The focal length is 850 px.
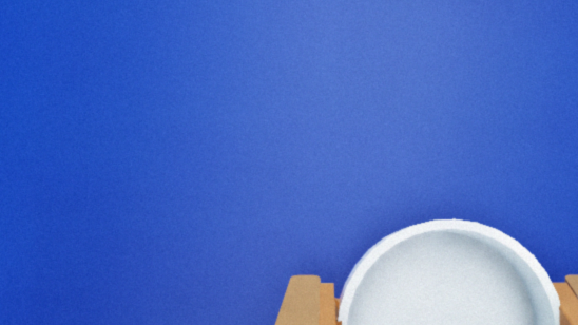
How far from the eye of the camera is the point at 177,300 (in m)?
0.16

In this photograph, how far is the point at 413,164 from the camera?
0.16 meters

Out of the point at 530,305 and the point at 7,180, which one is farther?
the point at 7,180

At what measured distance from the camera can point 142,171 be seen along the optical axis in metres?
0.16

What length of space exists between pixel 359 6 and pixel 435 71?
0.062 feet

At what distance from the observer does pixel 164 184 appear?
16.1 centimetres

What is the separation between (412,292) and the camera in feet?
0.42

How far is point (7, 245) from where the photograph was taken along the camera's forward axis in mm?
162

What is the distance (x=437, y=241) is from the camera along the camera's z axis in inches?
5.02

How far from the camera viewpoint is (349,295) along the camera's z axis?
0.12 metres

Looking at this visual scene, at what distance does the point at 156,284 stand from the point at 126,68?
0.04 metres

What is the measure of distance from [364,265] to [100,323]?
64 millimetres

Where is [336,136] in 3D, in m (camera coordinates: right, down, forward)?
(0.009, -0.005, 0.160)

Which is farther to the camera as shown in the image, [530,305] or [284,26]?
[284,26]

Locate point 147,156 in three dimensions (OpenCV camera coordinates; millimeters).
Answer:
(-27, -1, 162)

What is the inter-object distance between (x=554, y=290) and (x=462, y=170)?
4.7cm

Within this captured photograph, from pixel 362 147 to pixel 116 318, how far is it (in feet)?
0.18

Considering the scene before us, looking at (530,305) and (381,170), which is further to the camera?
(381,170)

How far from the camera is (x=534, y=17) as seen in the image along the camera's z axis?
0.16 m

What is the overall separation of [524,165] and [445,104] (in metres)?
0.02

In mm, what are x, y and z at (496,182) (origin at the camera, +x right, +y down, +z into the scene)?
(39, 4, 158)
